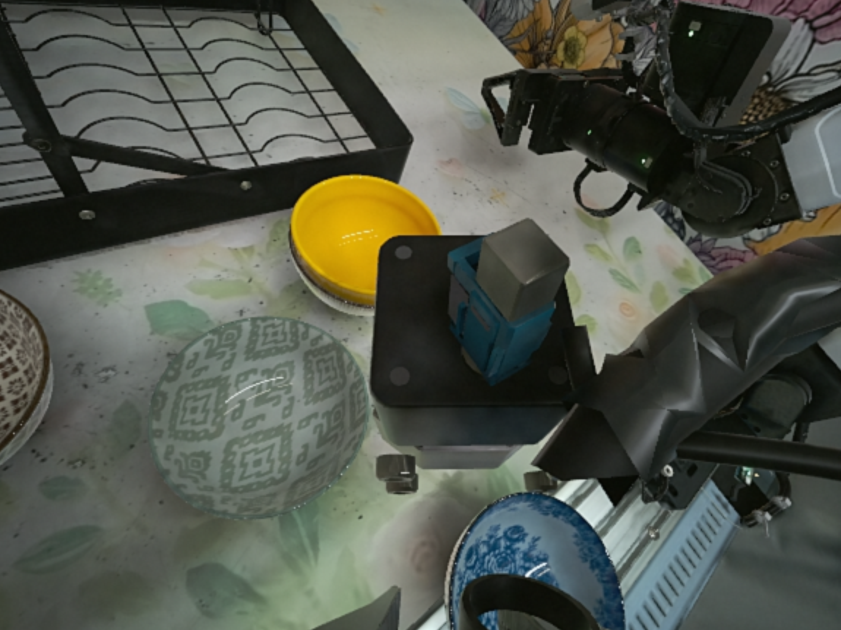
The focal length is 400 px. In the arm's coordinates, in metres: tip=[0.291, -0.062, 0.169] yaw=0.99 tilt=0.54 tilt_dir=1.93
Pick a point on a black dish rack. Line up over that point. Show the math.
Black dish rack: pixel (149, 218)
Going straight down, the gripper lands at: (375, 581)
Offset right in the picture ≈ -0.181 m
Offset up in the picture ≈ 0.217 m
Picture right, in the arm's axes = (cos(yaw), sin(yaw)) = (cos(0.99), sin(0.99)) = (0.549, 0.836)
Picture up, in the arm's axes = (-sin(yaw), cos(yaw)) = (-0.836, 0.549)
Move = offset right · picture right + offset up · picture up = -0.181 · (0.549, 0.836) + 0.217 · (-0.836, 0.549) = (-0.281, -0.032) m
Target = tip + move = (0.291, -0.062) + (-0.281, -0.032) = (0.010, -0.094) m
Distance to move = √((-0.281)² + (-0.032)²) = 0.283 m
Lined up before the move (within 0.02 m)? 0.283 ≥ 0.02, so no
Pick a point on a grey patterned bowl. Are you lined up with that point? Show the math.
Grey patterned bowl: pixel (228, 453)
Going straight down, the gripper lands at: (375, 581)
Offset right in the picture ≈ -0.101 m
Offset up in the picture ≈ 0.071 m
Picture right, in the arm's axes = (cos(yaw), sin(yaw)) = (cos(0.99), sin(0.99)) = (0.549, 0.836)
Picture up, in the arm's axes = (-sin(yaw), cos(yaw)) = (-0.836, 0.549)
Move = offset right · picture right + offset up · picture up = -0.101 · (0.549, 0.836) + 0.071 · (-0.836, 0.549) = (-0.115, -0.045) m
Target = tip + move = (0.291, -0.062) + (-0.115, -0.045) = (0.176, -0.107) m
Distance to move = √((-0.115)² + (-0.045)²) = 0.123 m
Lined up (within 0.02 m)? 0.123 ≥ 0.02, so no
